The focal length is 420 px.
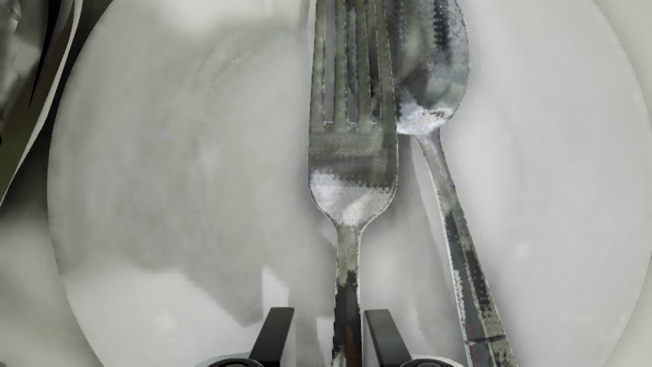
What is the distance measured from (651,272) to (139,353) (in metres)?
0.161

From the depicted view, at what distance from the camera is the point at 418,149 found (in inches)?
5.15

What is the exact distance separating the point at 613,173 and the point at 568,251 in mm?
26

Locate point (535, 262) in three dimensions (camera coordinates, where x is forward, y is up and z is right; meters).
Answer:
(0.126, -0.024, 0.064)

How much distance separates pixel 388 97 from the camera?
12.1cm

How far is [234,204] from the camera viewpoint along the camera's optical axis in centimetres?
13.2

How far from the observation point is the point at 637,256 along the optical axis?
0.116 m

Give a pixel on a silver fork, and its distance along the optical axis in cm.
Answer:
[336,163], 12.5 cm

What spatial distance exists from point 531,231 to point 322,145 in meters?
0.070

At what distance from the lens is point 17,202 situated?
0.136 meters

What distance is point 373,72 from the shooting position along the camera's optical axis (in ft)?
0.422

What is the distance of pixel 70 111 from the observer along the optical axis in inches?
4.60

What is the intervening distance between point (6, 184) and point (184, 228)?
0.049 m

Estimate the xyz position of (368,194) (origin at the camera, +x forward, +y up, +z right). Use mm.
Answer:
(120, -3, 12)

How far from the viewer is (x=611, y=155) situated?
11.9 centimetres
